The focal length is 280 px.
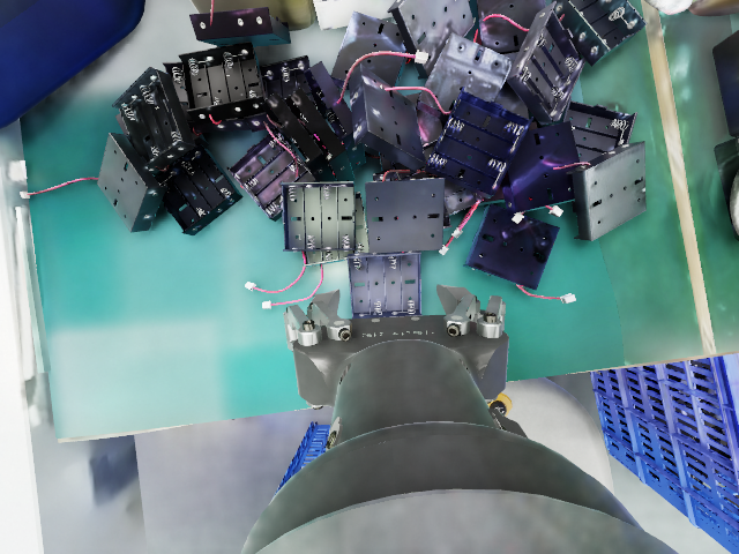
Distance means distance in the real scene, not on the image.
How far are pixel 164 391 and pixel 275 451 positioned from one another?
90.5cm

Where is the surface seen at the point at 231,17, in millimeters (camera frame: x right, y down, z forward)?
(-107, -201, 217)

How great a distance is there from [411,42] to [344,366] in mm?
265

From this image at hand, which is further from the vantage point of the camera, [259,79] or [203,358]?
[203,358]

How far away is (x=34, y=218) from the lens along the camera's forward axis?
284mm

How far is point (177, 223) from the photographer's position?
27.6 cm

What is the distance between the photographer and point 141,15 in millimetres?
277

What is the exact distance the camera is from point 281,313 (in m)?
0.270

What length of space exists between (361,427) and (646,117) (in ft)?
1.190

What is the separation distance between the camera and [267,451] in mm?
1009

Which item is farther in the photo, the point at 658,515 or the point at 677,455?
the point at 658,515

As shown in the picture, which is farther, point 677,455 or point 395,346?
point 677,455

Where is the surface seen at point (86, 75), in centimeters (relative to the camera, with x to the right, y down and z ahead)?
(-28.5, -20.3, 28.2)

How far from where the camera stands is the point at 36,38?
0.238 m

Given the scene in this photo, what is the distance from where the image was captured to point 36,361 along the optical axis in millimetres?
274

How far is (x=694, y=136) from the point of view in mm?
251

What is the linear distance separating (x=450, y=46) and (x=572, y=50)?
10.8cm
